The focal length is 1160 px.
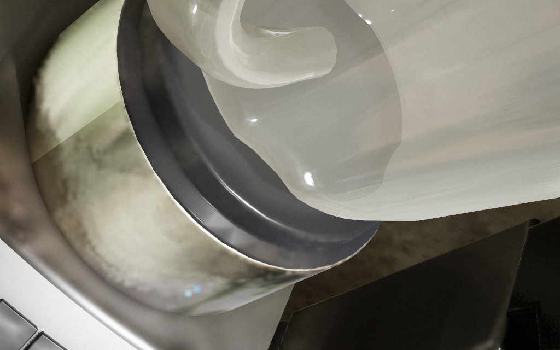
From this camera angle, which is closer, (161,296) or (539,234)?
(161,296)

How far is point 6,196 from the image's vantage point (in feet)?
1.034

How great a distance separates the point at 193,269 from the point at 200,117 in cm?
4.4

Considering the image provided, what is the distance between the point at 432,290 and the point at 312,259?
93mm

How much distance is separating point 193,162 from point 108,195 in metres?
0.030

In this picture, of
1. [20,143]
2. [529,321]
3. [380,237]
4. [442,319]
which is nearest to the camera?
[20,143]

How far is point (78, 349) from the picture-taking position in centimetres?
32.0

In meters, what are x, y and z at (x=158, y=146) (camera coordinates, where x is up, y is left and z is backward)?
(0.007, 0.030, -0.288)

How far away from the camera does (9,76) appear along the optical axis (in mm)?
329

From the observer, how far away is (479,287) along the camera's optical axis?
371 millimetres

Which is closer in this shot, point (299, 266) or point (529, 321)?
point (299, 266)

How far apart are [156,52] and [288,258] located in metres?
0.064

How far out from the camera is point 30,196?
1.049 ft

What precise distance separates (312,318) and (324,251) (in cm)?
13.5

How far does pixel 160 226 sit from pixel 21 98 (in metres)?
0.063

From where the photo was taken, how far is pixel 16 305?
31.3 cm

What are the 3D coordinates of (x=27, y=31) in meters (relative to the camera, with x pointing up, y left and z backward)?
(0.042, 0.074, -0.341)

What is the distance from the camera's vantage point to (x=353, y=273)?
533 millimetres

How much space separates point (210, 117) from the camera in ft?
0.953

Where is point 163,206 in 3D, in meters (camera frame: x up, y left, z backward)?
(-0.008, 0.030, -0.293)

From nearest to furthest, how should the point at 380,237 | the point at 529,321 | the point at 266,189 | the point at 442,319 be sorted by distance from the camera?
the point at 266,189 < the point at 529,321 < the point at 442,319 < the point at 380,237

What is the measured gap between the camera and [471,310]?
14.41 inches

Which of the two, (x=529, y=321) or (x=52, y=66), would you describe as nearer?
(x=52, y=66)
